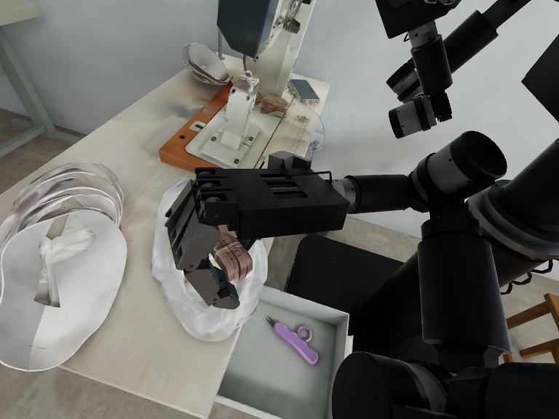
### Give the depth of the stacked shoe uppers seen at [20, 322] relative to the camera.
340 mm

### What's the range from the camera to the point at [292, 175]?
321 mm

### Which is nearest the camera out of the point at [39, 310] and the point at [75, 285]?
the point at [39, 310]

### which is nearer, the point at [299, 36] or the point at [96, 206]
the point at [96, 206]

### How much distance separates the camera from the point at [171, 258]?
447 mm

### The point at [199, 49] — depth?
984 mm

